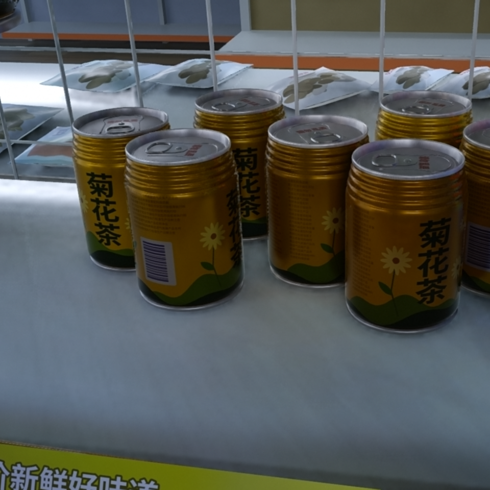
<question>Would the gold can seen at 182,198 make it through a 100 mm-wide passage? Reply YES or NO.</question>
<answer>YES</answer>
<question>Work out how far the snack bag seen at 327,90 is from the camera's viewpoint. [mm] Number only.</question>
<answer>716</answer>
<question>In this picture, how far from the camera is the gold can seen at 182,198 (mm)? Number only.</question>
<answer>389</answer>
